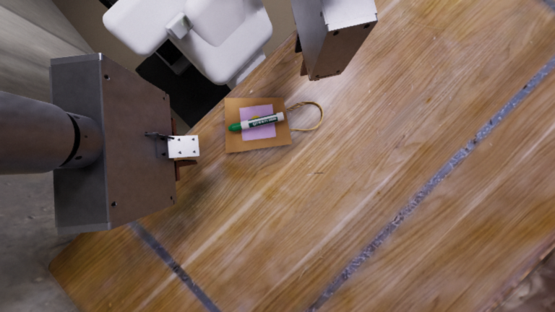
the brown paper bag at (231, 115) depth from viewpoint (mm) ... 370
the light purple paper note at (267, 132) depth from viewpoint (mm) ... 368
pixel (63, 113) depth from viewpoint (mm) ... 109
pixel (310, 159) depth from viewpoint (mm) ... 372
pixel (42, 195) depth from viewpoint (mm) ... 455
